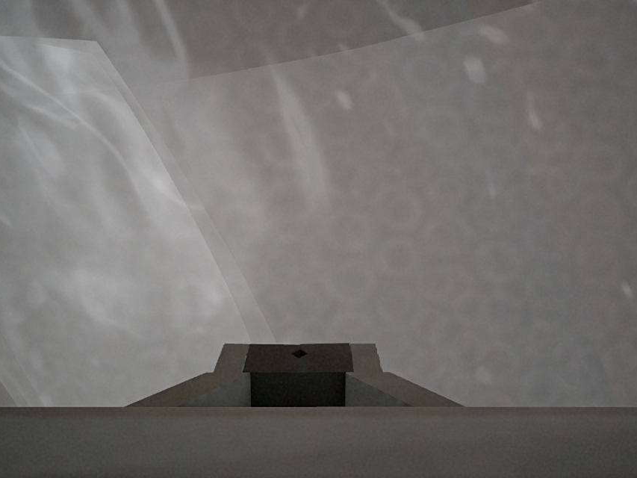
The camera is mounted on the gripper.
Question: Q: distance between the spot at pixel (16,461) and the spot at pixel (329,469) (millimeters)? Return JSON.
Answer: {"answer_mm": 32}

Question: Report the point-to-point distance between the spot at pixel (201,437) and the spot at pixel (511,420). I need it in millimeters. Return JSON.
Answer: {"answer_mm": 35}

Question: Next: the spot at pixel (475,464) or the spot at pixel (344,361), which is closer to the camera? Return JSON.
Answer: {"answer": "spot at pixel (475,464)"}

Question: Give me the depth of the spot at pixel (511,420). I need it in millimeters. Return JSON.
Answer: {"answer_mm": 82}

